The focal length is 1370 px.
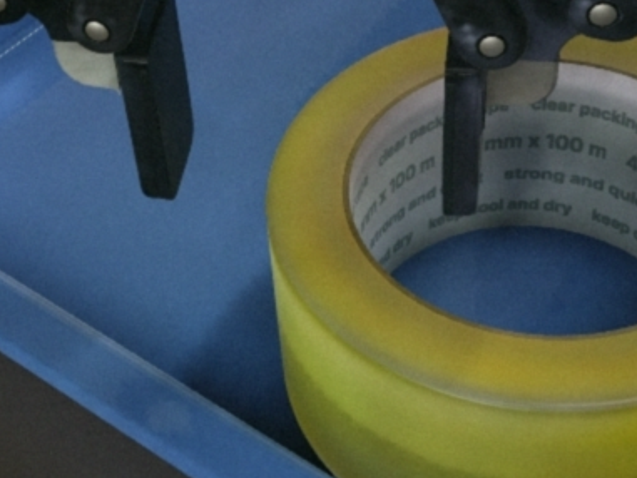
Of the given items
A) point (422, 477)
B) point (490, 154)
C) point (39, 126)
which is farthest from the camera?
point (39, 126)

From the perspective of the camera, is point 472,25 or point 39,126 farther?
point 39,126

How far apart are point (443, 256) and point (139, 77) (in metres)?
0.110

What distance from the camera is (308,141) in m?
0.286

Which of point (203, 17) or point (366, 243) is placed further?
point (203, 17)

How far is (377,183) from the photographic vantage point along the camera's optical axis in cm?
30.1

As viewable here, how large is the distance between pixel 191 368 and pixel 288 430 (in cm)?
2.9

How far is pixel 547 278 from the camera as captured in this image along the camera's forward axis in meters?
0.324

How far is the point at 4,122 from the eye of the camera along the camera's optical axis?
0.374m

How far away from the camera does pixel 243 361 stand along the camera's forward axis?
0.311m

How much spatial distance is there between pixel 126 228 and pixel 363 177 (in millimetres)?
77

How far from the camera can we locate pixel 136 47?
24.5 centimetres

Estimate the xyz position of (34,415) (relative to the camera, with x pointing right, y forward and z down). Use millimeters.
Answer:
(-65, 311, 40)

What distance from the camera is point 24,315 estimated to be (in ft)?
0.929

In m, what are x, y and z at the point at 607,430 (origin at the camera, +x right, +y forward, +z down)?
(0.050, 0.239, 0.033)

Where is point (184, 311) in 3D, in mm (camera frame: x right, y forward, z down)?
(-32, 323, 17)

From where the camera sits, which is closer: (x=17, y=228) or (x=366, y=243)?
(x=366, y=243)

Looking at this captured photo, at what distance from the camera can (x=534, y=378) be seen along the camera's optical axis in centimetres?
24.0

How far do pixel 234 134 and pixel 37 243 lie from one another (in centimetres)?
6.1

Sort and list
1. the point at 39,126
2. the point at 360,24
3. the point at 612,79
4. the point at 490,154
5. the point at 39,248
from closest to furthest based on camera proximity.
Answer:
the point at 612,79 → the point at 490,154 → the point at 39,248 → the point at 39,126 → the point at 360,24

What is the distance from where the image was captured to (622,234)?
1.070ft

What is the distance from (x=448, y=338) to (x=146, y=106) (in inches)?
2.73

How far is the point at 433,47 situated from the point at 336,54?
85 millimetres
